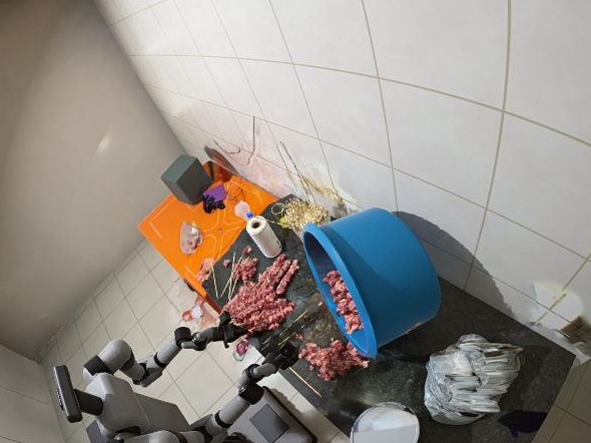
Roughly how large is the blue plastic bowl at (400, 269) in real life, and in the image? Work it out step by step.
Physical span: about 40.5 cm
Edge pixels: (346, 216), (404, 333)
Span in the image = sqrt((404 - 346)^2 + (333 - 216)^2) = 131 px
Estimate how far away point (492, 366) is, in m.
0.80
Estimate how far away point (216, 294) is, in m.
1.46
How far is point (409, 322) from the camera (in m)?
0.88
